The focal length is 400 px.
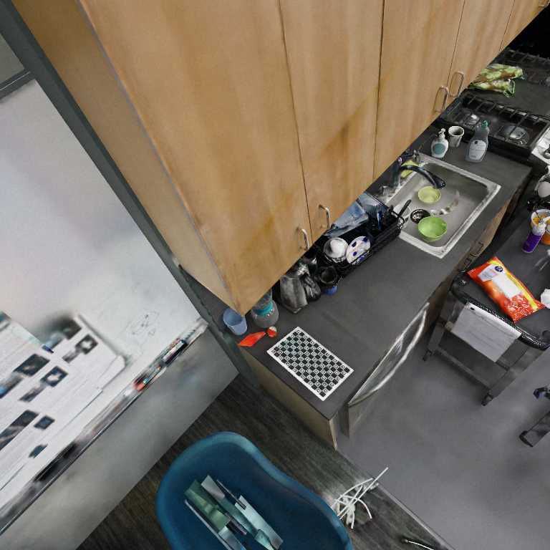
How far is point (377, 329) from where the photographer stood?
169.8cm

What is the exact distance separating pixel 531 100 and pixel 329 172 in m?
1.67

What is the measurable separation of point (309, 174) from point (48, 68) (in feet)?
2.11

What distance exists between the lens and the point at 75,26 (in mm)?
580

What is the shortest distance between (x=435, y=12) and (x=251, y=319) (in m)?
1.30

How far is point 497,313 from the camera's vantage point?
1673mm

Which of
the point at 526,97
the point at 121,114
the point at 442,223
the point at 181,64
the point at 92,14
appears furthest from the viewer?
the point at 526,97

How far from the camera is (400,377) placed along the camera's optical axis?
2.42 m

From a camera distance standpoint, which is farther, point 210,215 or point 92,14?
point 210,215

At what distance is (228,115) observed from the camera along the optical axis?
2.585 feet

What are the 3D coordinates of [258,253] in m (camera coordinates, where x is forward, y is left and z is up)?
(1.133, 0.045, 0.062)

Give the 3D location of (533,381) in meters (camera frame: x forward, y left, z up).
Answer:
(2.287, -1.468, -0.605)

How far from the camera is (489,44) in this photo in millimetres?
1611

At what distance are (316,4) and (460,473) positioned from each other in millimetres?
2229

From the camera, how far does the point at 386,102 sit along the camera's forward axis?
1.23 meters

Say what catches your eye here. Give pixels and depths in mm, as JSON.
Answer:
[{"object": "cabinet door", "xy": [403, 61], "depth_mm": 1178}, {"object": "dishwasher door", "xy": [399, 351], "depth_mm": 1846}]

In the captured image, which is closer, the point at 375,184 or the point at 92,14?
the point at 92,14

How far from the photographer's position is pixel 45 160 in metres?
1.01
